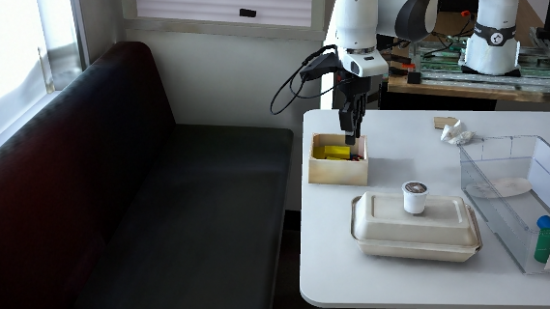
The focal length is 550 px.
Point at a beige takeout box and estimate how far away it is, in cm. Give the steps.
Location: (434, 238)
Edge pixels: (349, 222), (479, 230)
Apparent span = √((479 - 349)² + (230 - 222)²) = 130 px
Real span ≈ 24.1 cm
Distance from the camera = focal length × real span / apparent span = 550 × 24.1 / 130 = 102.0 cm
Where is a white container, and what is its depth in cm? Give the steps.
Location: (416, 193)
Edge pixels: (416, 181), (416, 213)
Apparent span = 213 - 181 = 32 px
Real span ≈ 5.9 cm
Distance from the camera = focal length × real span / apparent span = 550 × 5.9 / 32 = 101.4 cm
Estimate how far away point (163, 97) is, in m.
2.005
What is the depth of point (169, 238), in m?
1.488
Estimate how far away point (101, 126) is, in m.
1.529
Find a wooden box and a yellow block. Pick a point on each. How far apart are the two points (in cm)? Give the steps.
Wooden box: at (345, 170), depth ≈ 123.3 cm
Yellow block: at (342, 152), depth ≈ 131.8 cm
Difference across the image ≈ 3.5 cm
Depth difference = 131.8 - 123.3 = 8.5 cm
Total distance = √(difference across the image² + depth difference²) = √(3.5² + 8.5²) = 9.2 cm
